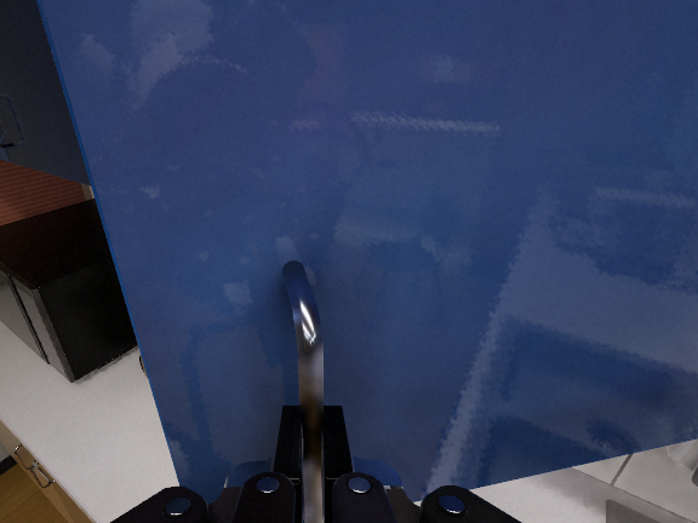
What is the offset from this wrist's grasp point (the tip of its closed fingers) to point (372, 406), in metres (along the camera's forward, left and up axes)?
(0.034, -0.022, -0.003)

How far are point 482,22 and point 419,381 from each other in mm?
128

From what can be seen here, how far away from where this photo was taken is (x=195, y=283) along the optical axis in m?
0.110

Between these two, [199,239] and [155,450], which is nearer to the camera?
[199,239]

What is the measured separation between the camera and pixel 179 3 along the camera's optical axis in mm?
78

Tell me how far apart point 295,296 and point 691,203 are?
0.506 ft

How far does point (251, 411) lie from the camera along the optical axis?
142 millimetres

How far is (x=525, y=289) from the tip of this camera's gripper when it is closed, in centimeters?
9.6

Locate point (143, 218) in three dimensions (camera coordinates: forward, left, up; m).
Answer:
(0.097, 0.057, 0.012)

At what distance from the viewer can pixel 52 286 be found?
2.651ft

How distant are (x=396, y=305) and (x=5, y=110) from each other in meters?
1.010

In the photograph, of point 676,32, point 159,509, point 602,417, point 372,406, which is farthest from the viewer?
point 602,417

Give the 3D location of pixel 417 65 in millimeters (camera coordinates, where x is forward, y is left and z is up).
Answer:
(100, -17, 51)

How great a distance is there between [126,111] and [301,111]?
0.140 ft

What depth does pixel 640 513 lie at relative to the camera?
2.586 feet

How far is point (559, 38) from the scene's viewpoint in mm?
109

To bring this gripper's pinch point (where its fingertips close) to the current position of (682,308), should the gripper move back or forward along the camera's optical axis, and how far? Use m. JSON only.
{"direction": "forward", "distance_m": 0.060}

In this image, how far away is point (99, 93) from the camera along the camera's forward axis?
0.081 metres

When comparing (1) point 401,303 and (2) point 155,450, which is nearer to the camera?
(1) point 401,303

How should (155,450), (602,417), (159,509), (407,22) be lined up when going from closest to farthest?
(159,509), (407,22), (602,417), (155,450)

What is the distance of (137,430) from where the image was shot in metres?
0.844

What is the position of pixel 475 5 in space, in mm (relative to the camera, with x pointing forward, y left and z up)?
(98, -31, 64)

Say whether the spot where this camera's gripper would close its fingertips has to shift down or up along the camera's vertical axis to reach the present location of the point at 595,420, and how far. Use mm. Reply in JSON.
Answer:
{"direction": "down", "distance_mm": 27}

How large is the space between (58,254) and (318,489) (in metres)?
1.104

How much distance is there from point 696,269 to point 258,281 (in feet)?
0.601

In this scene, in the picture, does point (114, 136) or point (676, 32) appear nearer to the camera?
point (114, 136)

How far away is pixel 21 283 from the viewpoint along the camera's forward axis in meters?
0.799
